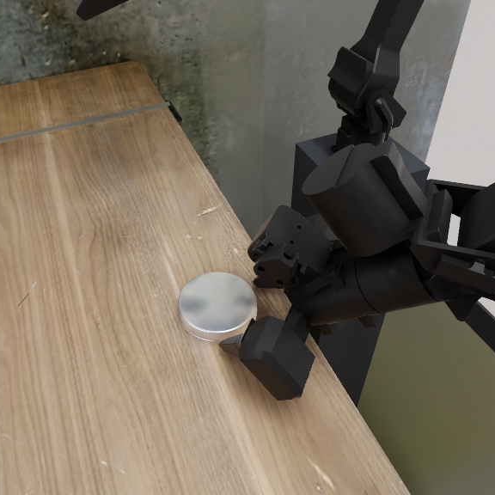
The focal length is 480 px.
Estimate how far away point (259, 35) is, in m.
1.083
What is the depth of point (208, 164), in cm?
125.9
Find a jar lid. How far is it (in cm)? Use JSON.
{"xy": [223, 305], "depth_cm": 49.8}
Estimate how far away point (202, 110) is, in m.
1.154
